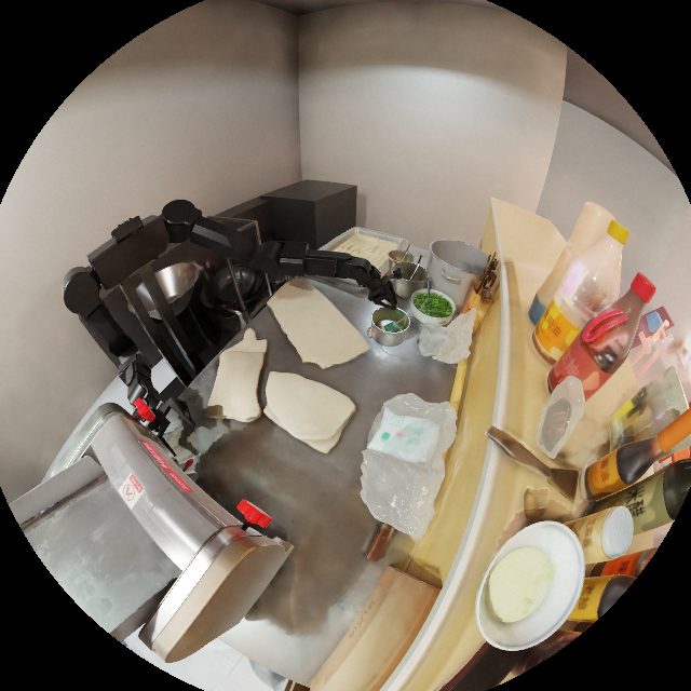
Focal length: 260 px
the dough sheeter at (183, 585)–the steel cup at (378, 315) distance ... 34.8 in.
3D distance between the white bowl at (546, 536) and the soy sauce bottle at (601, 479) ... 6.0 in.
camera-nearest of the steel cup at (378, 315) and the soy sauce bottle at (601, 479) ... The soy sauce bottle.
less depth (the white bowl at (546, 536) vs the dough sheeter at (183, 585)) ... The dough sheeter.
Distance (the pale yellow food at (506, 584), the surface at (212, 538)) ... 13.5 in.
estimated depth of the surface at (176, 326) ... 36.4 in.
